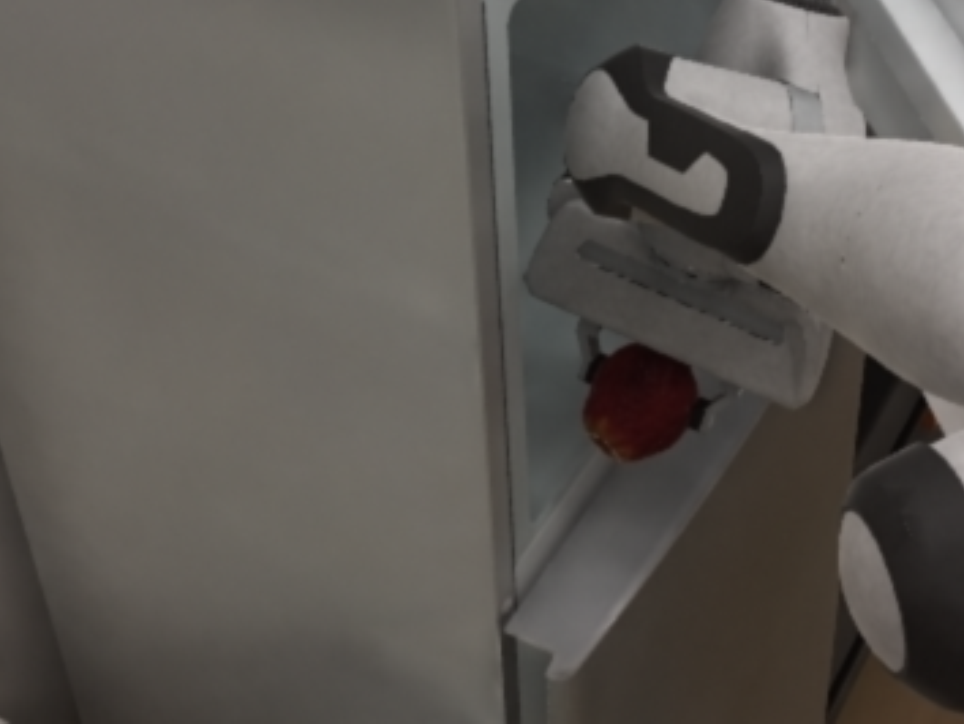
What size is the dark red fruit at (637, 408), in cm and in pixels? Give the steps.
Actual size ≈ 7.5 cm
Edge pixels: (615, 459), (662, 353)
Size in pixels = √((662 - 615)² + (459 - 353)²) = 116 px
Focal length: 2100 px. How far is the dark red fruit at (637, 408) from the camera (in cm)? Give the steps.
Depth = focal length × actual size / size in pixels = 2100 × 7.5 / 116 = 135.8 cm
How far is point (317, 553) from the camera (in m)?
1.43
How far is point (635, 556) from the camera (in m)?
1.42
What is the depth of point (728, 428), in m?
1.50
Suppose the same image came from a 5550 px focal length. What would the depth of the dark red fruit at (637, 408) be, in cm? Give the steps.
Depth = focal length × actual size / size in pixels = 5550 × 7.5 / 116 = 358.8 cm
